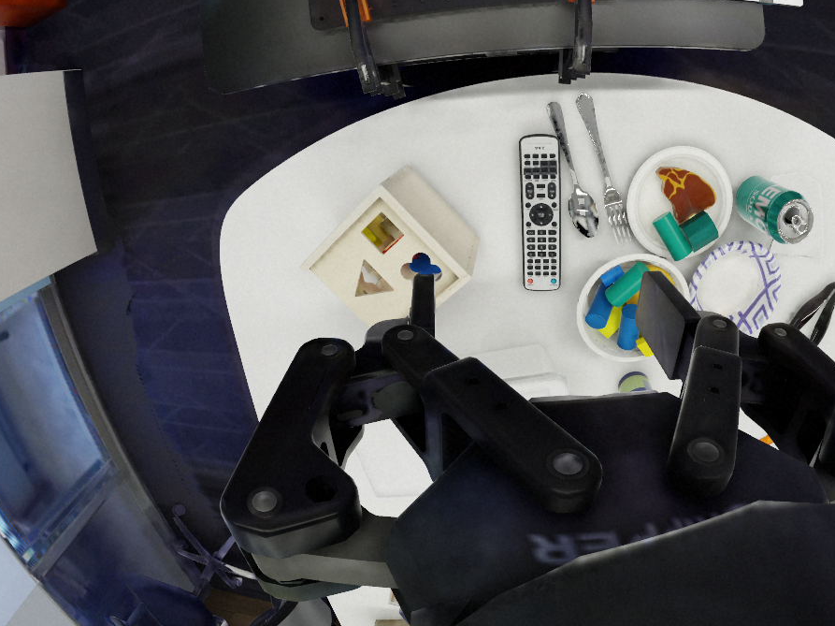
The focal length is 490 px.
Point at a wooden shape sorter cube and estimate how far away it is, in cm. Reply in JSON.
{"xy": [390, 197], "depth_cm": 49.8}
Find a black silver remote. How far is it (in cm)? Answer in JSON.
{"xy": [539, 177], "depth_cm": 59.0}
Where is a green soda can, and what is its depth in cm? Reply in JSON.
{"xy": [793, 221], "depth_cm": 47.1}
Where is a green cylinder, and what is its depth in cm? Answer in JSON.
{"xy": [678, 245], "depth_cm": 57.9}
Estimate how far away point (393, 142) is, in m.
0.62
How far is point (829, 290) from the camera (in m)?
0.59
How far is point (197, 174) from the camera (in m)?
1.47
